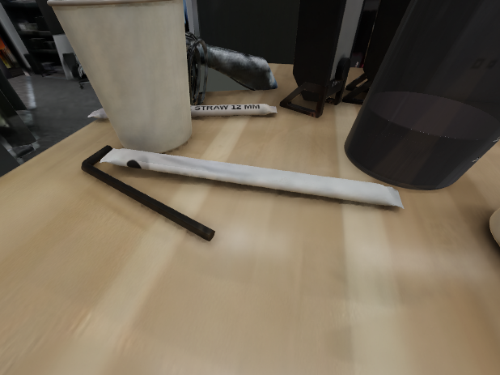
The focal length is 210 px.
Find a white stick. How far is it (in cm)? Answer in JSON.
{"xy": [193, 167], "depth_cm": 17.4}
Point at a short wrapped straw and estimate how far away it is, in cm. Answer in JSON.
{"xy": [246, 111], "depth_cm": 26.9}
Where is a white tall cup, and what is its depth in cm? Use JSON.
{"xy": [153, 82], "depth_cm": 17.0}
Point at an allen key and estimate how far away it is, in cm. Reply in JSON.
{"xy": [103, 176], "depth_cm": 18.5}
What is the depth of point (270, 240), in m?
0.142
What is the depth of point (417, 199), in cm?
16.4
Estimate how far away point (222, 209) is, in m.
0.163
